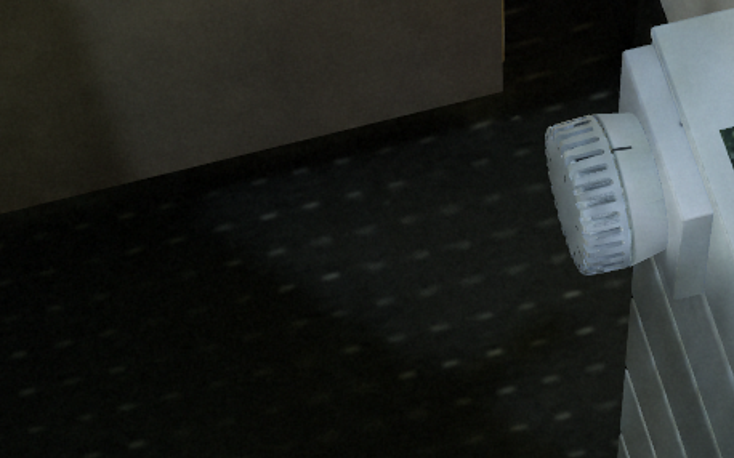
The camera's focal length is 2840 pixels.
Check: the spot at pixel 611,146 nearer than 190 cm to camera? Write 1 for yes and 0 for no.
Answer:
1
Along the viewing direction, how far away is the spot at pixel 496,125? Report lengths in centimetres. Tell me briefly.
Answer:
The spot at pixel 496,125 sits 174 cm from the camera.
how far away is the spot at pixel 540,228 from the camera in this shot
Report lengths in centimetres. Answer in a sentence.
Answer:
From the viewpoint of this photo, the spot at pixel 540,228 is 171 cm away.
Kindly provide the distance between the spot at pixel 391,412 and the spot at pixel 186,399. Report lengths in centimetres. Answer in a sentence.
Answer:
The Euclidean distance from the spot at pixel 391,412 to the spot at pixel 186,399 measures 12 cm.
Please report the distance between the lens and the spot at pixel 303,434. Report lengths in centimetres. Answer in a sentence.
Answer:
Measured from the camera, the spot at pixel 303,434 is 165 cm away.
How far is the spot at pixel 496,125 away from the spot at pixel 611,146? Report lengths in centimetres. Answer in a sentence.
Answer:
The 3D distance between the spot at pixel 496,125 and the spot at pixel 611,146 comes to 68 cm.
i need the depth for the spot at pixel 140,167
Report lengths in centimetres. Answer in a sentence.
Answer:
In camera coordinates, the spot at pixel 140,167 has a depth of 164 cm.
